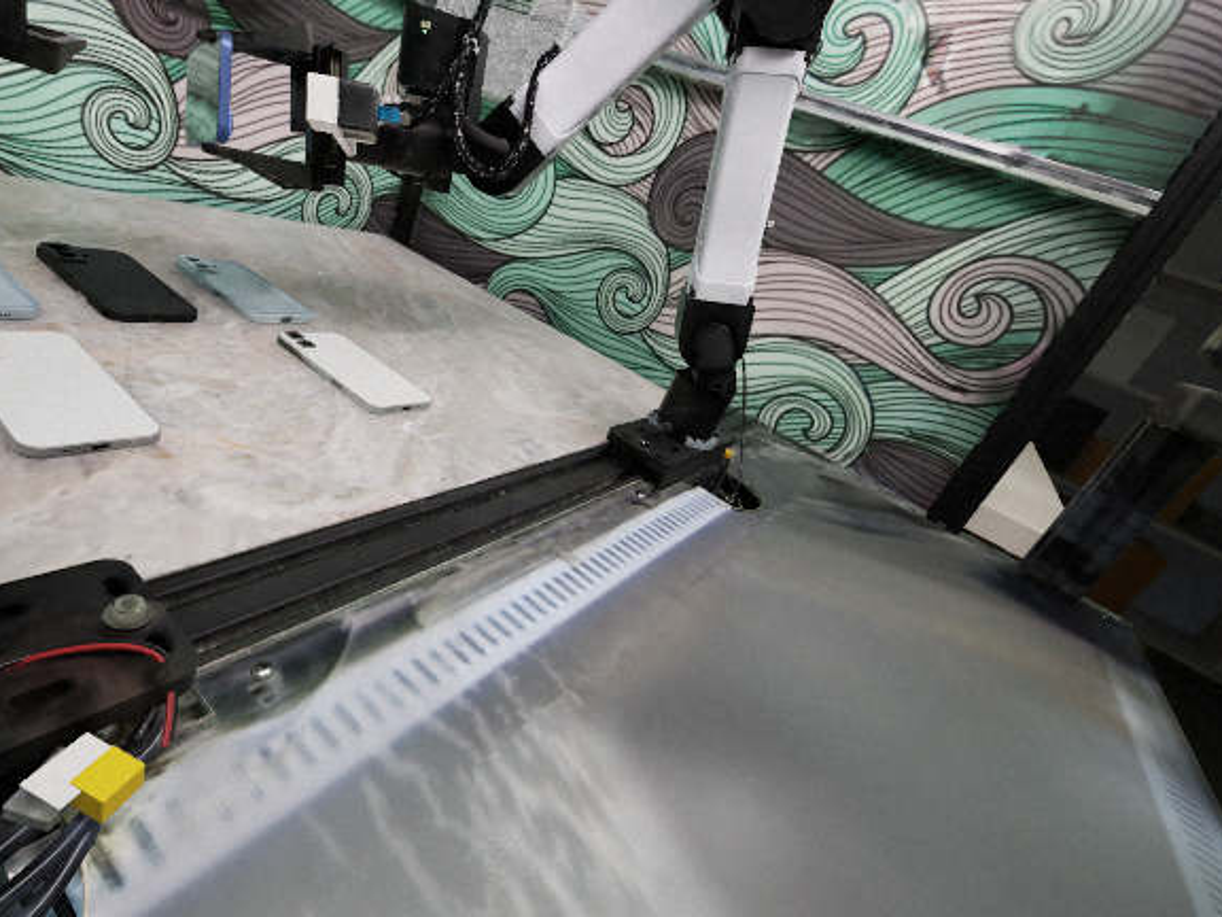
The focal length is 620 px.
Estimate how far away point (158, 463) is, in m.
0.359
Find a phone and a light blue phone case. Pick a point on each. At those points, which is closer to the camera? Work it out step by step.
Phone: pixel (204, 111), depth ≈ 47.3 cm
Light blue phone case: pixel (230, 283), depth ≈ 62.7 cm
Comparison: 47.3 < 62.7
Closer: phone
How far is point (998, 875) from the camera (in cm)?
30.4
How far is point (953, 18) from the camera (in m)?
0.714
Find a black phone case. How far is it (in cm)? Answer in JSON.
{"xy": [102, 268], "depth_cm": 54.9}
